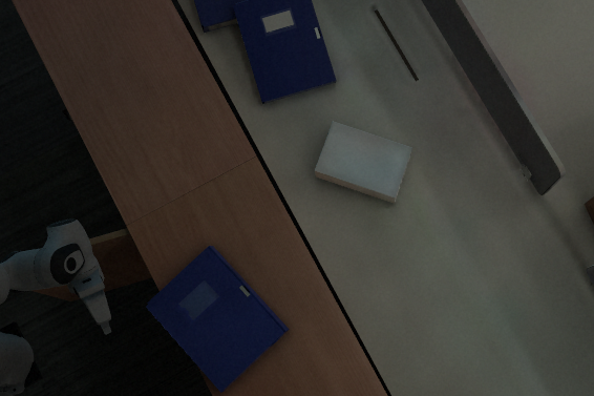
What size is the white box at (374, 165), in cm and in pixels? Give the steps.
True size ~ 25.3 cm
Opposite edges: (322, 148), (403, 175)
Apparent size = sqrt((403 - 322)**2 + (175 - 148)**2) = 85 px
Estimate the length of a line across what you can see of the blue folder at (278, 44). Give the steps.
True size ~ 23.3 cm
Opposite edges: (247, 54), (321, 32)
Apparent size = sqrt((321 - 247)**2 + (54 - 32)**2) = 77 px
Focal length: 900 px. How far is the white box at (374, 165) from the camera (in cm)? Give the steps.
Distance from the camera = focal length * true size / apparent size = 900 * 25.3 / 85 = 267.9 cm
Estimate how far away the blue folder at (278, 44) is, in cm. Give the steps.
Distance from the camera = focal length * true size / apparent size = 900 * 23.3 / 77 = 272.3 cm
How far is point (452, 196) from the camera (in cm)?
271.5
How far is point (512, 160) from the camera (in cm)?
274.5
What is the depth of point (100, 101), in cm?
260.5
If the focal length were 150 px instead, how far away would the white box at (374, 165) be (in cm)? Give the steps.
Distance from the camera = focal length * true size / apparent size = 150 * 25.3 / 85 = 44.6 cm
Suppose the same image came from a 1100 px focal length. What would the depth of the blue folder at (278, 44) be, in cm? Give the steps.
Distance from the camera = focal length * true size / apparent size = 1100 * 23.3 / 77 = 332.9 cm
